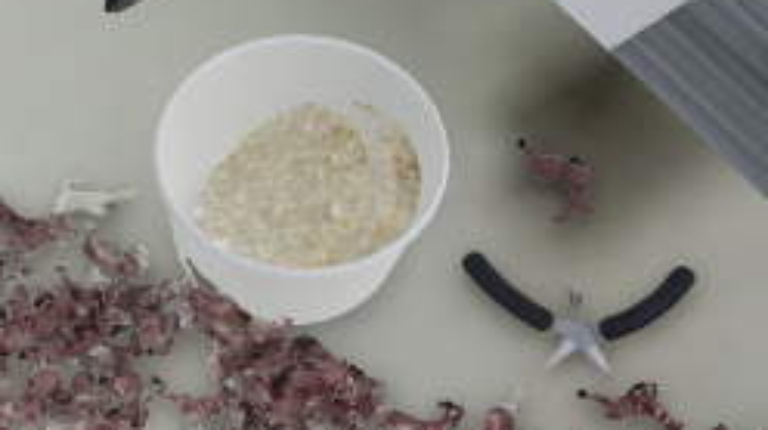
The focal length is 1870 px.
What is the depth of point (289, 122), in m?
0.974
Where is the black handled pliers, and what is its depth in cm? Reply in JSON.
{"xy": [679, 286], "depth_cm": 95.2}
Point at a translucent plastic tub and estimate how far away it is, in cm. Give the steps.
Pixel: (363, 75)
Edge pixels: (216, 284), (371, 51)
Apparent size = √((371 - 216)² + (284 - 51)²) = 280 px
Physical size ≈ 14.7 cm
Depth = focal length · physical size / apparent size = 1870 · 14.7 / 280 = 98.2 cm
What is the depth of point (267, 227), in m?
0.950
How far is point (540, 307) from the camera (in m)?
0.949
